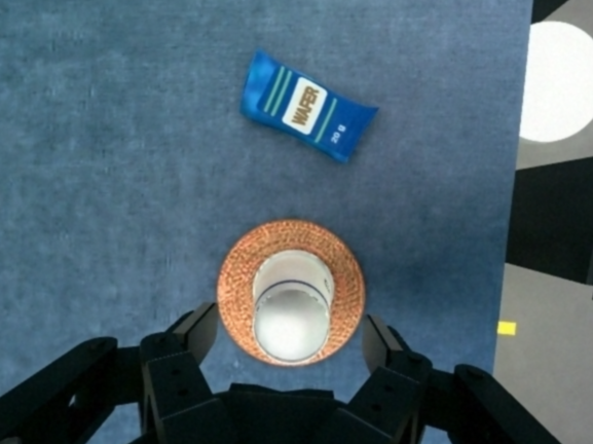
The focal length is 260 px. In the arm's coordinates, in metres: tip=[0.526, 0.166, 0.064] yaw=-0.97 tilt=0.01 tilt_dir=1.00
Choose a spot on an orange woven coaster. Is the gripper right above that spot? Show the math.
Orange woven coaster: pixel (344, 271)
Spot straight below the gripper: (293, 298)
Error right in the image ≈ 0.051 m
Error up in the image ≈ 0.000 m
Image right, in the arm's axes = (cos(yaw), sin(yaw)) = (cos(-0.97), sin(-0.97)) = (0.565, -0.825)
Image up, in the arm's axes = (-sin(yaw), cos(yaw)) = (0.825, 0.565)
Move = error right * image right + error up * image up = 0.051 * (0.565, -0.825) + 0.000 * (0.825, 0.565) = (0.029, -0.042) m
Target = tip + move = (0.526, 0.166) + (0.029, -0.042) = (0.555, 0.124) m
Length of the move = sqrt(0.029^2 + (-0.042)^2) = 0.051 m
Lined up (within 0.02 m)? 0.051 >= 0.02, so no
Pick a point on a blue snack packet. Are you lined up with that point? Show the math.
Blue snack packet: pixel (296, 99)
Spot straight below the gripper: (293, 298)
Error right in the image ≈ -0.012 m
Error up in the image ≈ 0.165 m
Image right, in the arm's axes = (cos(yaw), sin(yaw)) = (cos(-0.97), sin(-0.97)) = (0.565, -0.825)
Image up, in the arm's axes = (-sin(yaw), cos(yaw)) = (0.825, 0.565)
Move = error right * image right + error up * image up = -0.012 * (0.565, -0.825) + 0.165 * (0.825, 0.565) = (0.129, 0.103) m
Target = tip + move = (0.526, 0.166) + (0.129, 0.103) = (0.655, 0.269) m
Length of the move = sqrt(0.129^2 + 0.103^2) = 0.165 m
Lined up (within 0.02 m)? 0.165 >= 0.02, so no
